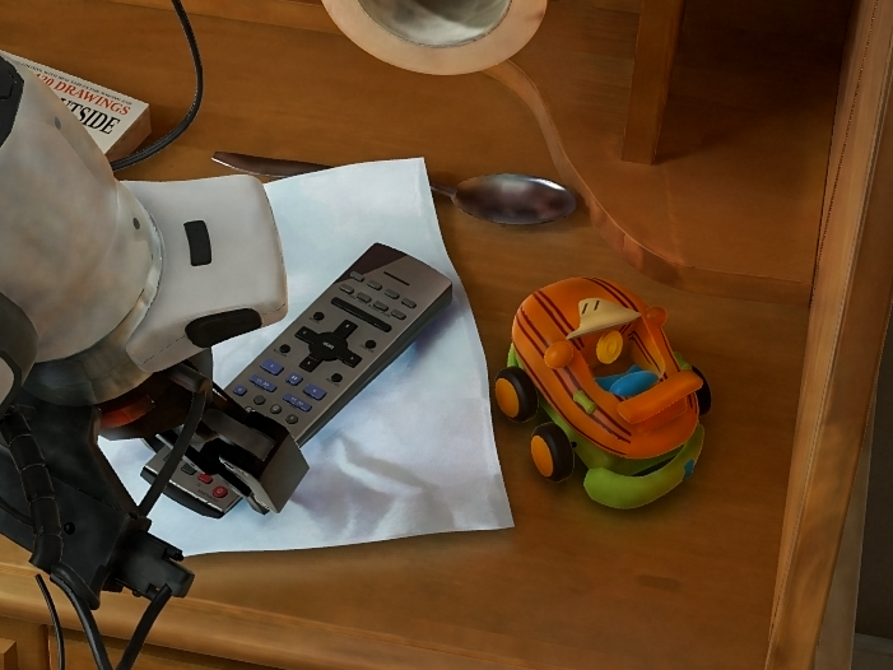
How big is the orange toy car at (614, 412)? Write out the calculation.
Actual span ≈ 12.1 cm
Edges: (540, 289), (663, 493)
Span in pixels = √((663 - 540)² + (493 - 289)²) = 238 px
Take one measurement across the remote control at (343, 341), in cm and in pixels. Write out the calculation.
Actual span ≈ 5.3 cm
Edges: (308, 305), (377, 376)
Span in pixels = √((377 - 308)² + (376 - 305)²) = 99 px
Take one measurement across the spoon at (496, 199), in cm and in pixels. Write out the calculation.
Actual span ≈ 6.8 cm
Edges: (452, 199), (577, 199)
Span in pixels = 577 - 452 = 125 px
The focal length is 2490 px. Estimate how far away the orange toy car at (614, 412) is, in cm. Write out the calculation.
Distance from the camera = focal length × actual span / span in pixels = 2490 × 12.1 / 238 = 126.6 cm
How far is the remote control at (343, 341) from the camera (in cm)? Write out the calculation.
Distance from the camera = focal length × actual span / span in pixels = 2490 × 5.3 / 99 = 133.3 cm
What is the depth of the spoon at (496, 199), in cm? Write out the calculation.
Distance from the camera = focal length × actual span / span in pixels = 2490 × 6.8 / 125 = 135.5 cm
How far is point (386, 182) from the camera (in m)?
1.36
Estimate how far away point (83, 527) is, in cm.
102.2
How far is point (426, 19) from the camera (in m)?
1.28
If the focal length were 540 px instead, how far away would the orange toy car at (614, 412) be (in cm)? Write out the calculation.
Distance from the camera = focal length × actual span / span in pixels = 540 × 12.1 / 238 = 27.5 cm
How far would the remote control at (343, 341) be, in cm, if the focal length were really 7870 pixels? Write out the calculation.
Distance from the camera = focal length × actual span / span in pixels = 7870 × 5.3 / 99 = 421.3 cm
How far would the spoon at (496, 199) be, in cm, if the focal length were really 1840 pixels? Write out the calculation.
Distance from the camera = focal length × actual span / span in pixels = 1840 × 6.8 / 125 = 100.1 cm
